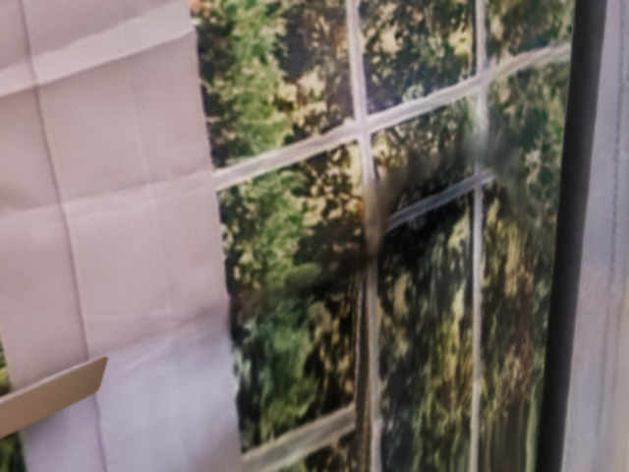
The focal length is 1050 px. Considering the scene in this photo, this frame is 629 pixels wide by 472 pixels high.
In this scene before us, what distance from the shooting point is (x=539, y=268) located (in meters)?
0.96

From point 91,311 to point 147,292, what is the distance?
3.8 cm

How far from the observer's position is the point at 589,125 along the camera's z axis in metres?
0.79

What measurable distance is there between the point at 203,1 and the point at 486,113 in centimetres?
29.3

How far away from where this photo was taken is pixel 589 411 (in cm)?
110.9

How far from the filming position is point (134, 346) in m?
0.66

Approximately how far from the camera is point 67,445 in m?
0.65

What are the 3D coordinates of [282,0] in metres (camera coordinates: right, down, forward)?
(-0.020, -0.149, 0.662)

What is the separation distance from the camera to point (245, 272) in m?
0.70

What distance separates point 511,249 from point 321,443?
0.25m

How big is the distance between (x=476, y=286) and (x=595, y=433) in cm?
34.3

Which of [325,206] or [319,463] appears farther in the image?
[319,463]

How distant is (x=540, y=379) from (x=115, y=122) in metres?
0.56

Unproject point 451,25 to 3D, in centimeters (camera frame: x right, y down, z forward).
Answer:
(10.1, -15.5, 76.8)

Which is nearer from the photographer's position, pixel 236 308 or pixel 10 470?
pixel 10 470

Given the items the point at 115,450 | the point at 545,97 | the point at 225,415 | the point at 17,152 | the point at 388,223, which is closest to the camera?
the point at 17,152

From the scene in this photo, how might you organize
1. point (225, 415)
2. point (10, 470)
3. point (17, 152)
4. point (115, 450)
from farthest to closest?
point (225, 415), point (115, 450), point (10, 470), point (17, 152)

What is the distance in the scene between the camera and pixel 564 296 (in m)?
0.86

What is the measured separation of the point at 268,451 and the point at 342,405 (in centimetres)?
7.2

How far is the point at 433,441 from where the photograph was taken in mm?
906

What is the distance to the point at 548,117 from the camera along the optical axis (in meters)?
0.91

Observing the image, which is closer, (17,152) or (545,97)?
(17,152)

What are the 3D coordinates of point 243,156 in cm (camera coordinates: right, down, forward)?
(-4.6, -5.1, 67.2)
